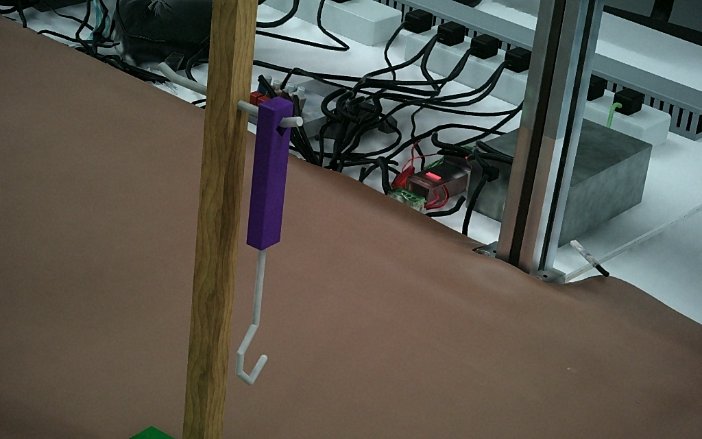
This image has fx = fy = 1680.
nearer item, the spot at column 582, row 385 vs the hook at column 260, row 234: the hook at column 260, row 234
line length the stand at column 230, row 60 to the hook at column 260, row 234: 0.11m
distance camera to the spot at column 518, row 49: 1.94m
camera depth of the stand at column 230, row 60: 1.04m
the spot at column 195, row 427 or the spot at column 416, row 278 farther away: the spot at column 416, row 278
